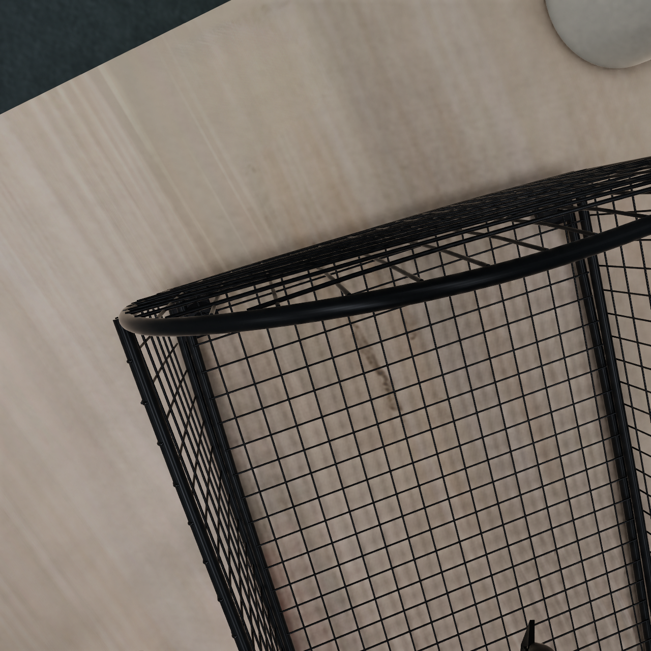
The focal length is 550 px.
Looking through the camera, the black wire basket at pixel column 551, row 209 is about 0.12 metres away.
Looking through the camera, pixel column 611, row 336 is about 0.28 metres away.
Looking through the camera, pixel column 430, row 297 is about 0.10 metres away.
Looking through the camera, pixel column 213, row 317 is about 0.10 metres away.
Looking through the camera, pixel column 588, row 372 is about 0.28 metres away.
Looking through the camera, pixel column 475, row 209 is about 0.19 metres away.
